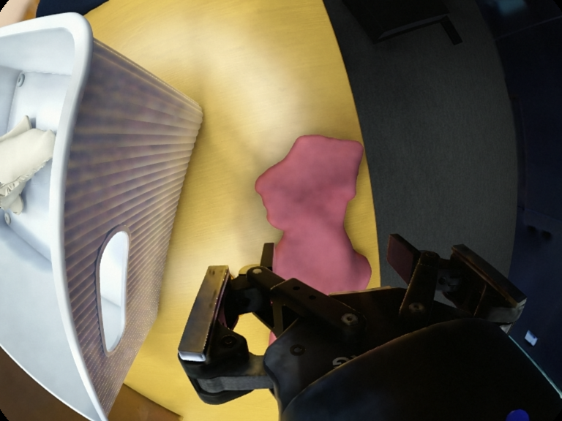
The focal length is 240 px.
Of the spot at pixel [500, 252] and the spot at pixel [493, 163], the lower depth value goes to the spot at pixel [493, 163].
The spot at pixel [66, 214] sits 62mm from the camera.
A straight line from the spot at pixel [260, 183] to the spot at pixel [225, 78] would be 104mm long.
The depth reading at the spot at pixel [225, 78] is 189mm.
